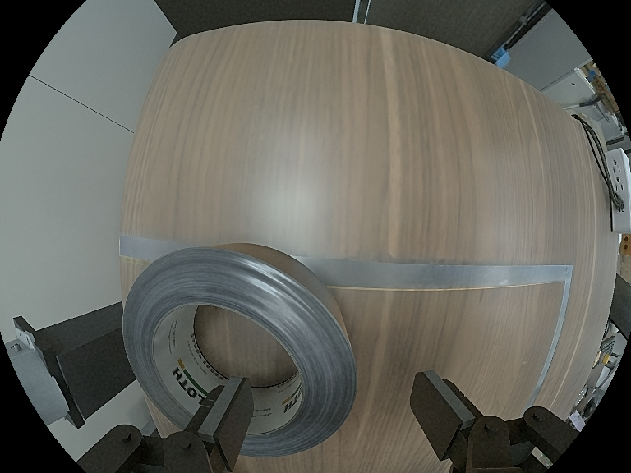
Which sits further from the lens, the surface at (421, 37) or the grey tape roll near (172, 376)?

The surface at (421, 37)

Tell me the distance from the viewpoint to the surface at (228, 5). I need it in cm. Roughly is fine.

77 centimetres

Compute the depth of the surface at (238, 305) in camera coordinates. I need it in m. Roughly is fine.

0.09 metres

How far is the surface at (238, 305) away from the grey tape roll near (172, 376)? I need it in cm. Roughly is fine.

8 centimetres

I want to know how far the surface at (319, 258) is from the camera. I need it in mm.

141 millimetres

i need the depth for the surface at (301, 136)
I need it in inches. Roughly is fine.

6 inches

